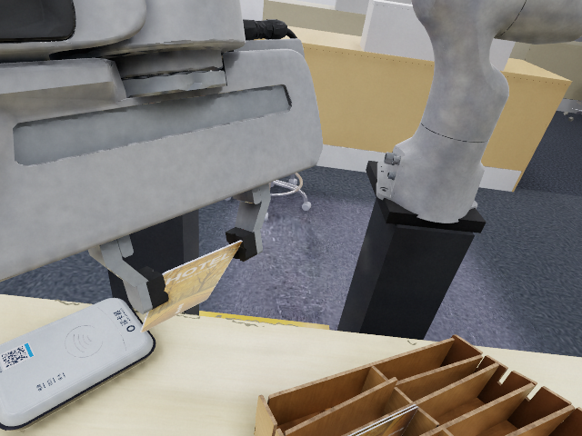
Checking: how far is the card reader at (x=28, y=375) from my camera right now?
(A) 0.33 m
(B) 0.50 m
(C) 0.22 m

A

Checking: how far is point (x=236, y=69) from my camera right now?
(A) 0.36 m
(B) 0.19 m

B

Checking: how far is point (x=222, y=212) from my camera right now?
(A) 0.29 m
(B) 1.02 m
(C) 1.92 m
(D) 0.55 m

C

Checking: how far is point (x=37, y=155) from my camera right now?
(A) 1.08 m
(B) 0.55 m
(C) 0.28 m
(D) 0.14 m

D

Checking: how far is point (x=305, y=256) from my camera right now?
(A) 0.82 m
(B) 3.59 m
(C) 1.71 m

C

